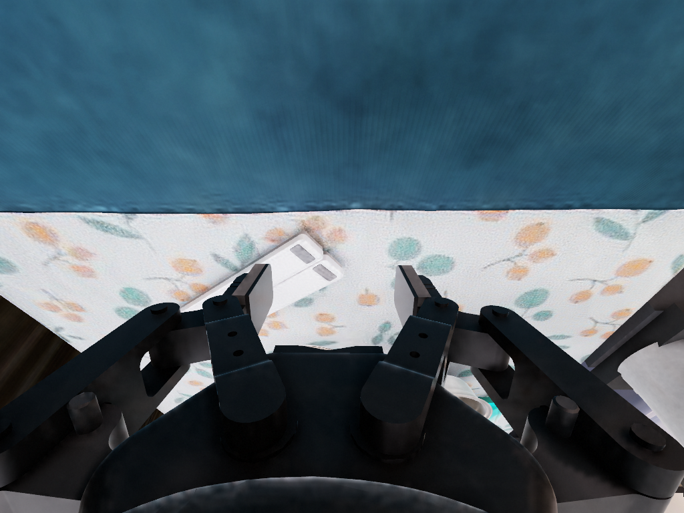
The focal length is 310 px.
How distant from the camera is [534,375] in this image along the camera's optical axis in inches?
3.15

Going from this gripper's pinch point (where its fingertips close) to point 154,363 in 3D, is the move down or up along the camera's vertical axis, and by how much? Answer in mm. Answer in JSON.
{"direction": "down", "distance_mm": 23}

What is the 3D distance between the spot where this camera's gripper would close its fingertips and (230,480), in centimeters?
10.6

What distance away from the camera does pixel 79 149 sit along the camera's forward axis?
221mm

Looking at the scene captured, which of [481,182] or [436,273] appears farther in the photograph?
[436,273]

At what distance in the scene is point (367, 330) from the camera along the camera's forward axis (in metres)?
0.381

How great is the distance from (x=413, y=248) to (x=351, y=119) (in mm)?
129

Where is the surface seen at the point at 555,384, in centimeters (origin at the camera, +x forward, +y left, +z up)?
(7.3, -5.1, -3.0)

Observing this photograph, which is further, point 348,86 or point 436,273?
point 436,273

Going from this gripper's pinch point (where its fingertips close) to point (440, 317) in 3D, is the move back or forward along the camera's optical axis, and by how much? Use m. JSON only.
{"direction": "back", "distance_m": 0.053}

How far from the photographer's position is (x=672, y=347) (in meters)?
0.345

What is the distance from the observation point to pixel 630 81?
18.6 cm

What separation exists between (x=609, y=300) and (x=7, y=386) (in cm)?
98.3

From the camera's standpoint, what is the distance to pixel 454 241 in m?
0.275

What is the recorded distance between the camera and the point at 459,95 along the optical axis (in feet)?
0.632

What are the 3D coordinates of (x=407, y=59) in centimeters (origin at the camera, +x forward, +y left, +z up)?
(17.9, -3.8, 11.5)

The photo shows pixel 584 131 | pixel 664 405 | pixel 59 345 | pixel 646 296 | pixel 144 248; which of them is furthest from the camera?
pixel 59 345

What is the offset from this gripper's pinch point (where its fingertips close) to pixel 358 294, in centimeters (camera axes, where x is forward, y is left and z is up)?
(17.7, -2.2, -2.8)

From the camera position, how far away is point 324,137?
0.698ft

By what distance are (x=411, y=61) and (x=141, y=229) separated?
25.2 centimetres

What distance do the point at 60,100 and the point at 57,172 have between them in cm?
6.3

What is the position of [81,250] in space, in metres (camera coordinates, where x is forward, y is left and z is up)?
(0.289, 0.245, 0.005)

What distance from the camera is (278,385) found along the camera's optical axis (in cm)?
6.1

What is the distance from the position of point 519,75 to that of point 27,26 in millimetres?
282

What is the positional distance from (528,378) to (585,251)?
10.51 inches

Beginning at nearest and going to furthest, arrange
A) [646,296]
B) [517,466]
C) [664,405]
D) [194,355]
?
[517,466] < [194,355] < [646,296] < [664,405]

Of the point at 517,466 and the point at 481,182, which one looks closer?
the point at 517,466
